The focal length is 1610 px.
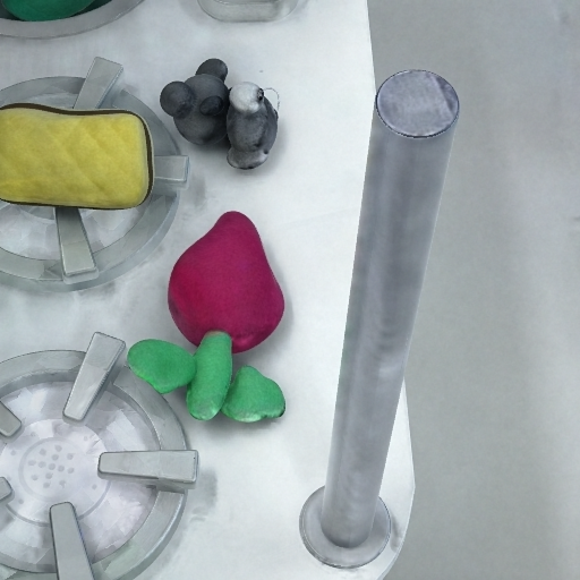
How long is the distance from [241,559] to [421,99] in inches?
14.19

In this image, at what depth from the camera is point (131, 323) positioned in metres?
0.837

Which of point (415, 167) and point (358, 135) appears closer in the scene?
point (415, 167)

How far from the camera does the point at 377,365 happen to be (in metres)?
0.600

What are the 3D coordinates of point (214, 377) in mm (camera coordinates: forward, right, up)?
(788, -37, -43)

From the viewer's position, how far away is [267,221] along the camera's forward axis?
0.869 m

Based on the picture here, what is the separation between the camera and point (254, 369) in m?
0.813

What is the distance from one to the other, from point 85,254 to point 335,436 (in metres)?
0.209

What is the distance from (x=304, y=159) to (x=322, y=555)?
230 millimetres

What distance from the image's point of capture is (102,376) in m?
0.793

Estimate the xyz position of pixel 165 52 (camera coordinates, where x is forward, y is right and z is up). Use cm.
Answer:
(92.1, -7.1, 13.6)

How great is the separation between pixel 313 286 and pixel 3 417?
177 mm

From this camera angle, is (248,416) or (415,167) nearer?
(415,167)

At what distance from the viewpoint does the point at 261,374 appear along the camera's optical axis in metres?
0.813

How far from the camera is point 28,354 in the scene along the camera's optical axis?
0.813 meters

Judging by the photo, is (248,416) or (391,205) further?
(248,416)

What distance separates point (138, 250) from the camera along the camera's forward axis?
844mm
